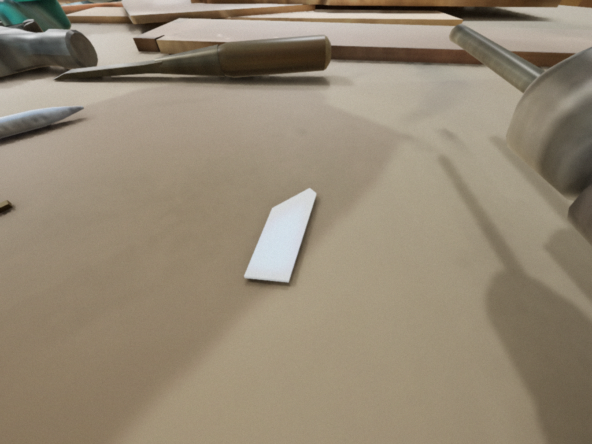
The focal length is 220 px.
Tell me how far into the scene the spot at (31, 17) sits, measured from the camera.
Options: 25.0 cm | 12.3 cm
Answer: 25.0 cm
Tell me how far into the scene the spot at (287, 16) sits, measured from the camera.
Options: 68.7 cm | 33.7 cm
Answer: 33.7 cm
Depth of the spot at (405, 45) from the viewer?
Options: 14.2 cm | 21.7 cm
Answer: 21.7 cm
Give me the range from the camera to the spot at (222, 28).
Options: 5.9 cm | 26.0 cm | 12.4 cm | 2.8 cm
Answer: 26.0 cm
